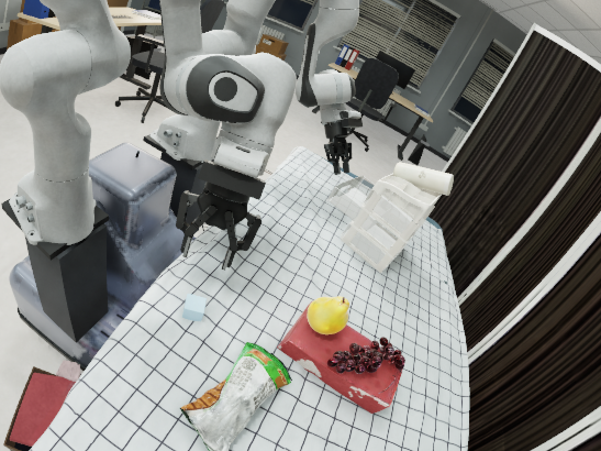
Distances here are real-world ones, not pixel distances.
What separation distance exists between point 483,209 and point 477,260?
24.9 centimetres

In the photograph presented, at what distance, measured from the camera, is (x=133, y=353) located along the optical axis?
1.509 feet

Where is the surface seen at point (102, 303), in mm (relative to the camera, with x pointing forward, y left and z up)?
(764, 530, -206)

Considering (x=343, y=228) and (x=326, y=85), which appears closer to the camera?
(x=326, y=85)

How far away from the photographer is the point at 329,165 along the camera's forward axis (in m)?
1.337

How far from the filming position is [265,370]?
50.2cm

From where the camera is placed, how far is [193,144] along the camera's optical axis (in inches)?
35.93

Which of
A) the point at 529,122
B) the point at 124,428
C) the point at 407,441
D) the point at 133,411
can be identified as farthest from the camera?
the point at 529,122

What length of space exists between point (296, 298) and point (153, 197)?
432mm

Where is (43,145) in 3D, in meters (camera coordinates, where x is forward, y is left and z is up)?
(0.413, 0.415, 0.127)

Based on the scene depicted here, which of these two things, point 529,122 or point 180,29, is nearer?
point 180,29

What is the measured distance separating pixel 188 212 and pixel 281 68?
0.717 metres

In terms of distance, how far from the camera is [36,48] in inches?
11.51

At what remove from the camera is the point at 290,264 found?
31.04 inches

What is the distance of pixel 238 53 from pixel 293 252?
0.538 meters

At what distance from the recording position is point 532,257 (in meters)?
1.028

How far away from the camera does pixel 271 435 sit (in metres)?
0.453
